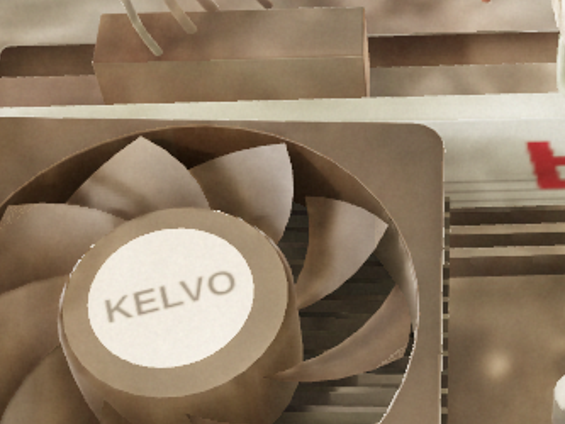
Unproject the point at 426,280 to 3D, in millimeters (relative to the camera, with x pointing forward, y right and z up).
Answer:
(213, 21, -10)

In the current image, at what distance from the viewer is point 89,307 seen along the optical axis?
21.2cm

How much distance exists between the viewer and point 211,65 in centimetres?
28.8

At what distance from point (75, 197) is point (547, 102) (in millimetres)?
81

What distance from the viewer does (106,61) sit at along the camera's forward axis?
289 millimetres

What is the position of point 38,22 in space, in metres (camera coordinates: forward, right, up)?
(0.329, -0.053, 0.041)

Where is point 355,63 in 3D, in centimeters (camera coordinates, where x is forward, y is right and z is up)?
(28.6, 1.4, 2.8)

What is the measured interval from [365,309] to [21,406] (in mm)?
55

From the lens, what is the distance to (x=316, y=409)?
22.1 centimetres

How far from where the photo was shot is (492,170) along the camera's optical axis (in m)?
0.265

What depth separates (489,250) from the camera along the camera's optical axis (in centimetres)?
26.9

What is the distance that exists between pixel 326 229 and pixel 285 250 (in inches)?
0.43

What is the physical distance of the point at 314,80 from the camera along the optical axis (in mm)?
290

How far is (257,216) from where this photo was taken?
22.9 centimetres

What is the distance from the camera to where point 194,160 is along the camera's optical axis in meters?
0.240
